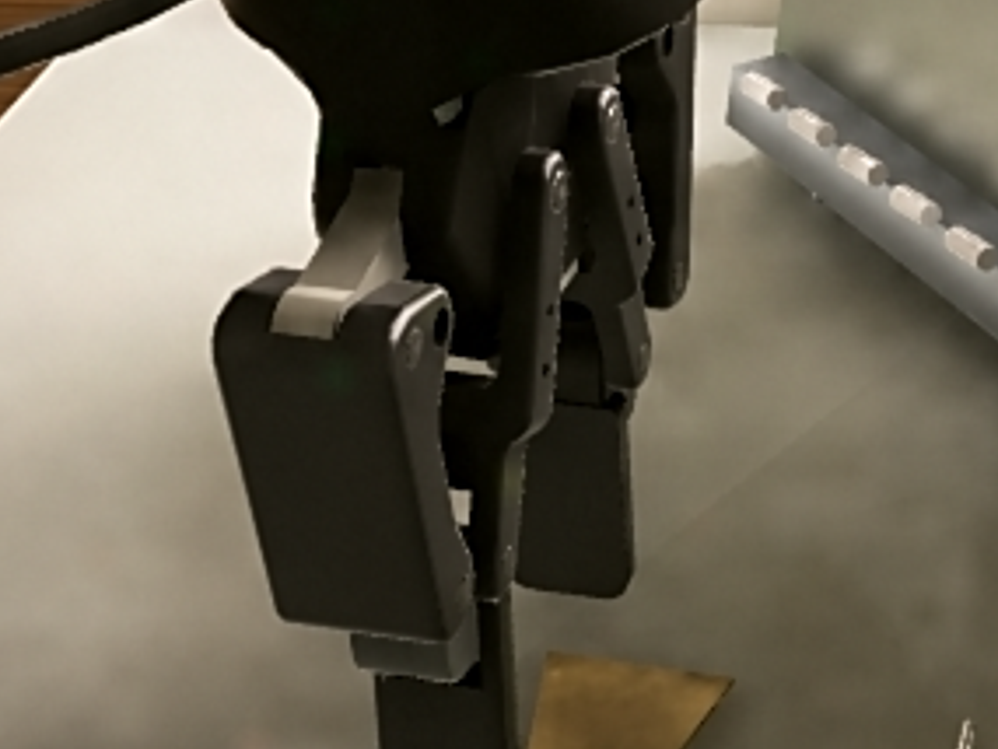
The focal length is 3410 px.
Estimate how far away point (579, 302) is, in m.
0.58
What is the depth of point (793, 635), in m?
0.60
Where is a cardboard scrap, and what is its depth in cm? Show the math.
Location: (604, 715)
Opposite edges: (536, 715), (692, 737)
Apparent size = √((692 - 536)² + (737 - 715)²) = 158 px
Physical size ≈ 2.8 cm
Depth = focal length × physical size / apparent size = 3410 × 2.8 / 158 = 60.4 cm
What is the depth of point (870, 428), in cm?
66.9
